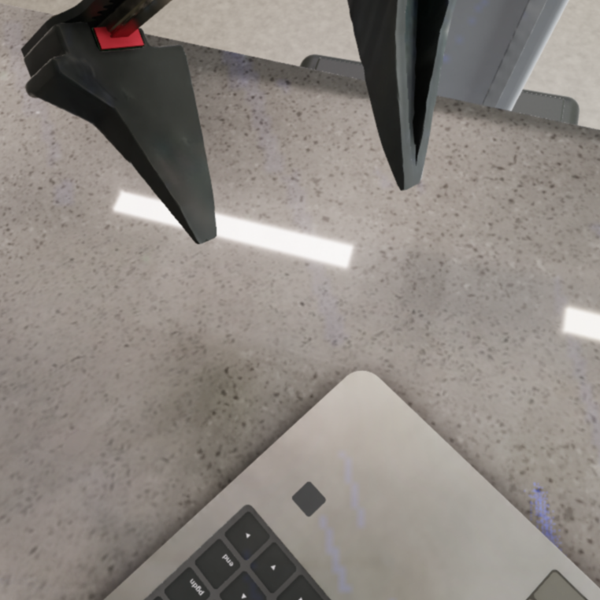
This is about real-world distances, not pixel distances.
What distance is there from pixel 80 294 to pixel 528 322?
0.252 metres

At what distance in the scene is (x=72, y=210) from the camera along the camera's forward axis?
0.341 meters

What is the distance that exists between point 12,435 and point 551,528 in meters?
0.272

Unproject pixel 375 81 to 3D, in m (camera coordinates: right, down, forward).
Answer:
(0.018, -0.053, 0.140)

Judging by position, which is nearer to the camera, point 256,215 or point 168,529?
point 168,529

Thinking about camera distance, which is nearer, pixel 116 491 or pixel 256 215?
pixel 116 491

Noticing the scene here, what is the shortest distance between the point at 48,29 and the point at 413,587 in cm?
26.6

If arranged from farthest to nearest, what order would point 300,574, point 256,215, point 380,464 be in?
point 256,215, point 380,464, point 300,574

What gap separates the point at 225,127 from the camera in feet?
1.217

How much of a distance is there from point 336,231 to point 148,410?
0.152 meters

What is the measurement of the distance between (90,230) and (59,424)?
0.399ft

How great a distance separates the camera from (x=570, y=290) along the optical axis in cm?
32.8

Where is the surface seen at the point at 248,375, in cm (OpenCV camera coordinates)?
(-2.9, 4.1, 30.1)

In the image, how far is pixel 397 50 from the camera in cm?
13.4

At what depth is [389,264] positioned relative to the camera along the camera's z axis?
1.088ft

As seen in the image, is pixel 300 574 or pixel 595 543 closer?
pixel 300 574

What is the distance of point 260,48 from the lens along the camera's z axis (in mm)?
1500

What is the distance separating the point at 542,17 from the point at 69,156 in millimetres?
522

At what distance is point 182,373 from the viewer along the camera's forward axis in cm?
30.0

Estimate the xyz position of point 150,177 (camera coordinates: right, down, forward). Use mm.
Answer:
(-55, -45, 201)

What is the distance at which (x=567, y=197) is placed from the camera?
354 millimetres

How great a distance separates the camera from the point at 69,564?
25.8cm

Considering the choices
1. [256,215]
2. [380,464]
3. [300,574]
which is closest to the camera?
[300,574]
